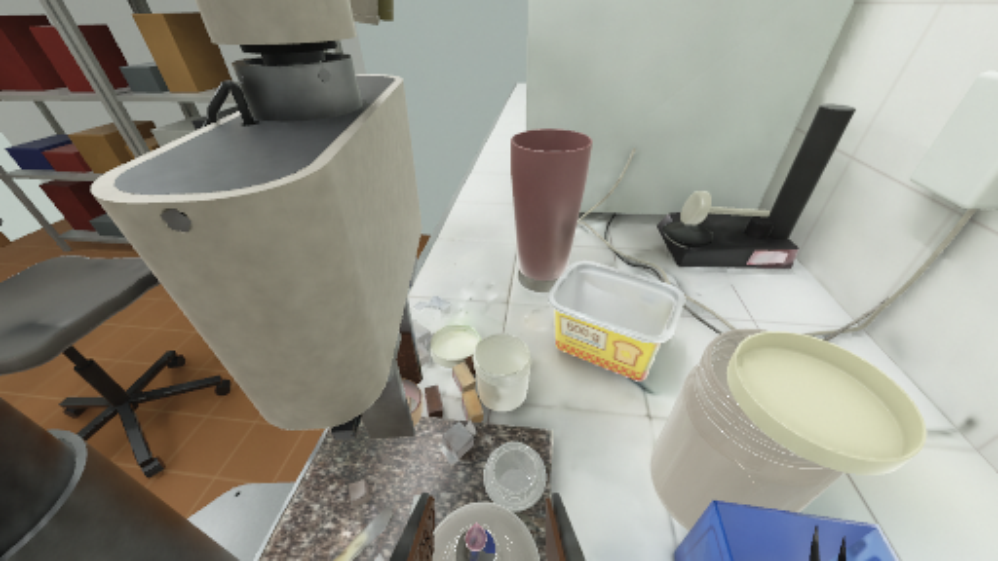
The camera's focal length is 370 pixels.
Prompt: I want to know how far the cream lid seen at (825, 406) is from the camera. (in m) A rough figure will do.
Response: Around 0.20 meters.

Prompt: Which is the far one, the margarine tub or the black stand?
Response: The black stand.

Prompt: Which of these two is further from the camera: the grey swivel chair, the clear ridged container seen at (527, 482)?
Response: The grey swivel chair.

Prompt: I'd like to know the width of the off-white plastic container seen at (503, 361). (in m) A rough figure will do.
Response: Around 0.05 meters.

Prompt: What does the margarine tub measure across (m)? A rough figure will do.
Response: Around 0.12 meters.

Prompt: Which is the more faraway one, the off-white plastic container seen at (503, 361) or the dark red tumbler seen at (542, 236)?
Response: The dark red tumbler.

